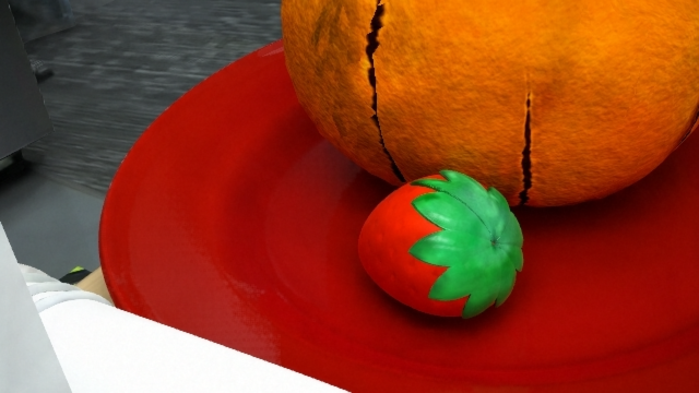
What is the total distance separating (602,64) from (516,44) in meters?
0.023

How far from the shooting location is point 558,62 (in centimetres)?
22.9

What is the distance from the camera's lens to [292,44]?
0.271 metres

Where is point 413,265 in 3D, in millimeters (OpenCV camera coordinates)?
(17, 18, 234)

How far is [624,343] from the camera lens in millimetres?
238

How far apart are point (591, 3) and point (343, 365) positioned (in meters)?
0.112

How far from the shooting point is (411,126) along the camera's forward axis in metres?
0.246

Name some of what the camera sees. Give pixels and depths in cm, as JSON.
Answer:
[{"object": "small toy fruit", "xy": [449, 221], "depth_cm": 23.2}]

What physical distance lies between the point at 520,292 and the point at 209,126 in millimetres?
140

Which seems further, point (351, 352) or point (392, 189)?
point (392, 189)

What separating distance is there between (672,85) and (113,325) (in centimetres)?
15.7

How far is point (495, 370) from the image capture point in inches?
9.18

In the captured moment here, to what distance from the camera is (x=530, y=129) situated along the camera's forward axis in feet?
0.786

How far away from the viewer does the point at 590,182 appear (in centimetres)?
25.6

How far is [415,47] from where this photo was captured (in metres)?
0.234

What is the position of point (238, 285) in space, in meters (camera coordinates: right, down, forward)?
(-0.033, 0.026, 0.266)

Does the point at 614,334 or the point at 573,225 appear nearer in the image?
the point at 614,334

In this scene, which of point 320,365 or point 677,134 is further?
point 677,134
